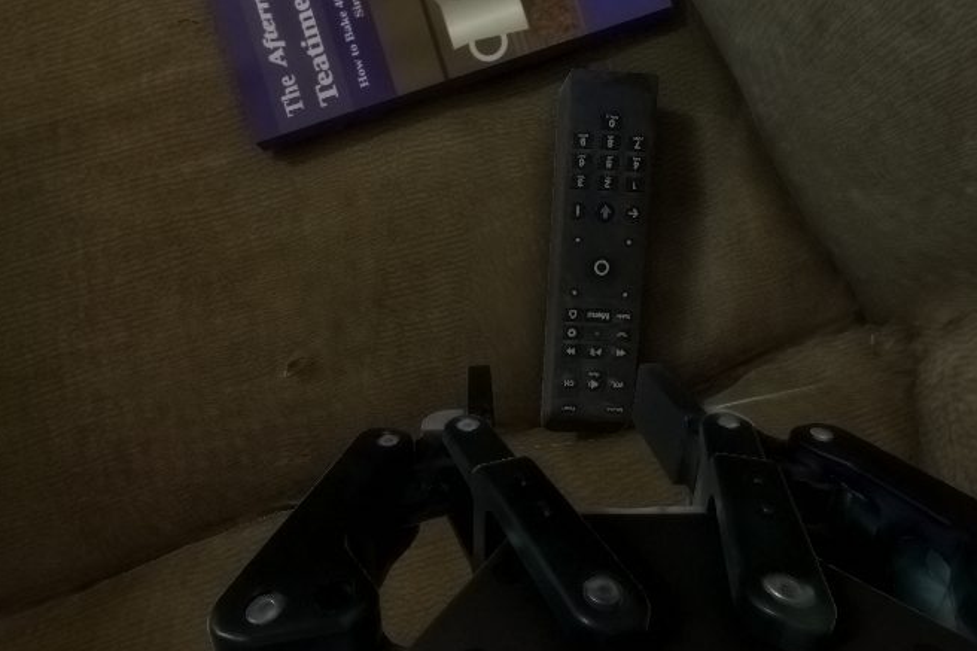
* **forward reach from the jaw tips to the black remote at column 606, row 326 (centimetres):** 8.7
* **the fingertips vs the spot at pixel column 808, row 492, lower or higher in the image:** higher
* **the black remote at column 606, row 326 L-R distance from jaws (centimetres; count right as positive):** 3.9
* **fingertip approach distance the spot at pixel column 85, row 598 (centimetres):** 7.1
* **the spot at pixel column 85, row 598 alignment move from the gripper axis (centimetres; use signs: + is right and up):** -26.0, -17.4
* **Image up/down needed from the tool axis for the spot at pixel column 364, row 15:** up
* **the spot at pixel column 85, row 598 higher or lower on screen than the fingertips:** lower
